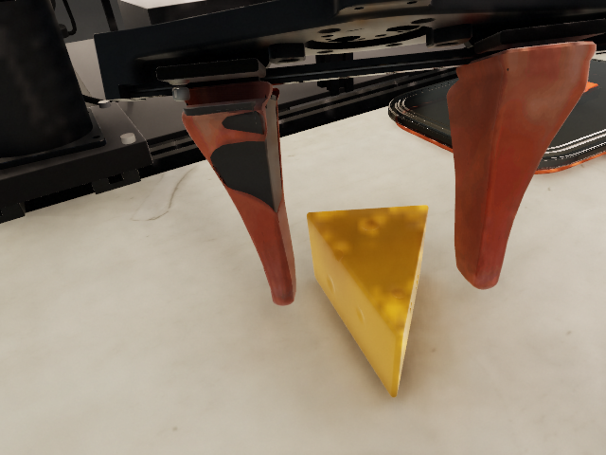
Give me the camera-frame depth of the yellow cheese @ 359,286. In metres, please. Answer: Looks like 0.142 m.
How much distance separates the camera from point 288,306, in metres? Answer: Looks like 0.184 m.
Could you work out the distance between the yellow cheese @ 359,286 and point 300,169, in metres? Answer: It's about 0.161 m.
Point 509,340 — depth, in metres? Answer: I'd estimate 0.160 m.
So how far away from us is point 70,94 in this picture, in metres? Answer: Somewhere near 0.275 m.
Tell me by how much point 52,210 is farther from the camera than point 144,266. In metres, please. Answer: My estimate is 0.056 m.
